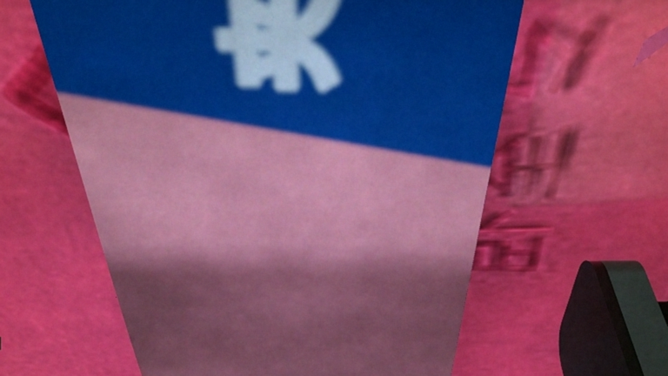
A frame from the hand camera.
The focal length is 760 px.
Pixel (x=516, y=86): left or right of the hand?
Right, I think.
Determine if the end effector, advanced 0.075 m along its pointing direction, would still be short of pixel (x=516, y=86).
No
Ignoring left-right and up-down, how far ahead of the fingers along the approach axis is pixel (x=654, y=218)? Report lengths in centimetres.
4.7 cm.
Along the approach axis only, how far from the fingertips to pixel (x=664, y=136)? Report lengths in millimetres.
46 mm in the pointing direction.
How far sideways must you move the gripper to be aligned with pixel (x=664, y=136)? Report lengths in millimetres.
76 mm to the right, approximately.
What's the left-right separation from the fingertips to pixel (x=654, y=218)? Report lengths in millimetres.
Should be 81 mm to the right.
